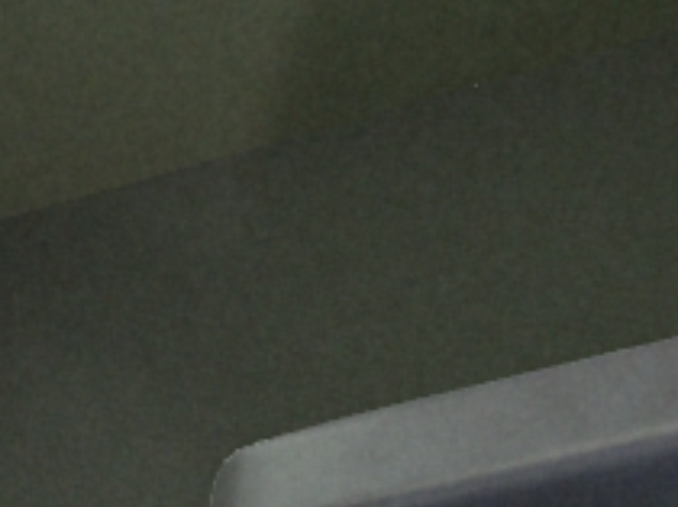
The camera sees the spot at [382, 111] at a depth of six feet.
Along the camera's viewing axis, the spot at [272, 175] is six feet out.
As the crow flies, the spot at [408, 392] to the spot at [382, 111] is two feet.
